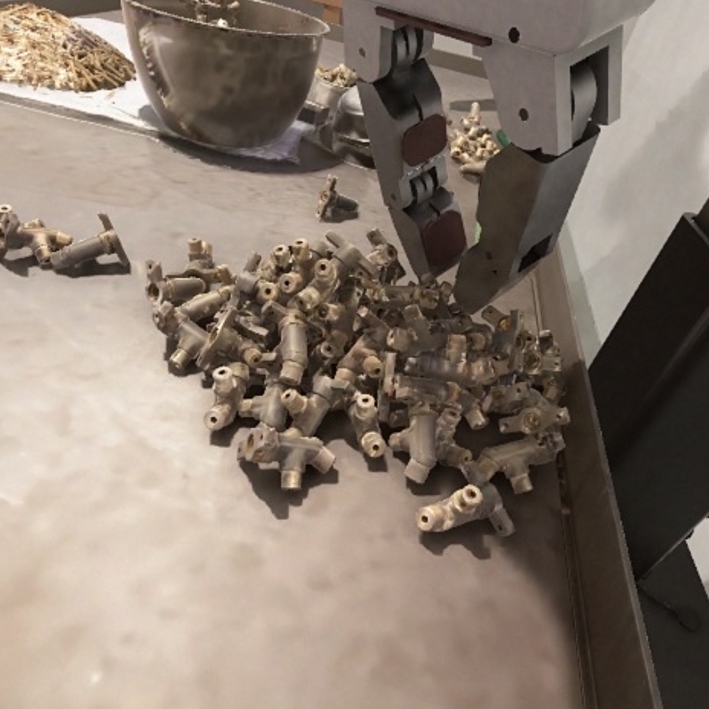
- lens-to-valve at <223, 339> distance (centimetres): 28
- point <112, 263> distance from lens (centimetres): 36
- measured depth of point <523, 197> (centimetres): 24
- depth to the large metal container at <254, 80> (centimetres): 49
- deeper object, point <14, 165> vs point <5, 558>: point <14, 165>
- depth of point <356, 514> (centimetres): 24
